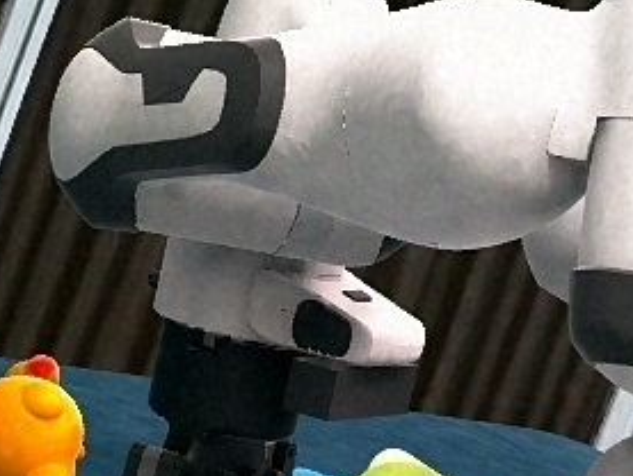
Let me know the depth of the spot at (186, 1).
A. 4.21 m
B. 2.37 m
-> A
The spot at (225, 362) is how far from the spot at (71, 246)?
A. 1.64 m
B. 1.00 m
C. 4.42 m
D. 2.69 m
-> B
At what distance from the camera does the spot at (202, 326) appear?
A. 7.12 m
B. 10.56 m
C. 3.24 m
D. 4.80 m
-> C
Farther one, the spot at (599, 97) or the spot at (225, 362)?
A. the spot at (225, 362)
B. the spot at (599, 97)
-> A
